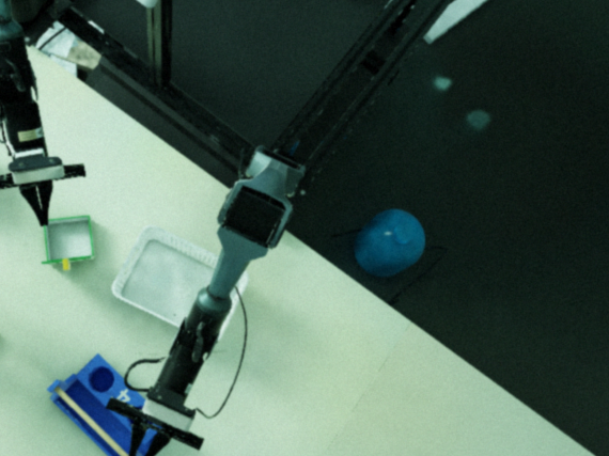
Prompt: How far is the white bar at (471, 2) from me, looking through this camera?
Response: 262 cm

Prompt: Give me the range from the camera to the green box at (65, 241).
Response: 154 cm

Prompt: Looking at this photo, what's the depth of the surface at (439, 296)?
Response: 243 cm

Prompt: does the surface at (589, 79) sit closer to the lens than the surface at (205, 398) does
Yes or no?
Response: no

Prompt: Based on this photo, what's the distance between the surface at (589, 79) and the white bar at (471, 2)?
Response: 46 cm

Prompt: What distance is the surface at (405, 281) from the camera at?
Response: 242 cm

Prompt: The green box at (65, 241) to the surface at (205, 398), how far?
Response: 40 cm

